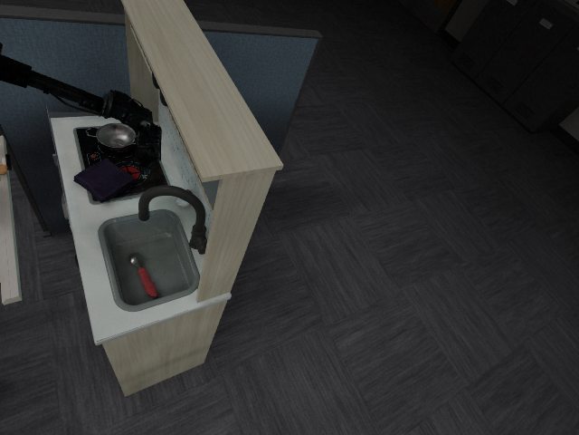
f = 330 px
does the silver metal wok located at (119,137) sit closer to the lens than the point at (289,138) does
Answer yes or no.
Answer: Yes.
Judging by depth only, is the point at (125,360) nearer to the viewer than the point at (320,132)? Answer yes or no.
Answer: Yes.
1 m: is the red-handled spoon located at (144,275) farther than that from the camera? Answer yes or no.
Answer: No.
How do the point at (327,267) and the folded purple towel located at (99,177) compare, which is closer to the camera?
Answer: That would be the folded purple towel located at (99,177).
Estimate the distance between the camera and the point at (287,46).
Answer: Approximately 1.188 m.
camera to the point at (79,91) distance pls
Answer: Looks like 0.625 m.
